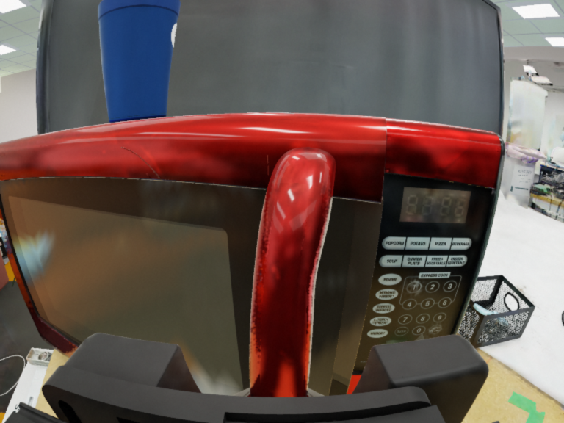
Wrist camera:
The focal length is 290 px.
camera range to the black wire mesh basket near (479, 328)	31cm
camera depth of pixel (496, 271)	52cm
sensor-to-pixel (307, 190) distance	9cm
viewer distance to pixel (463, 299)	20cm
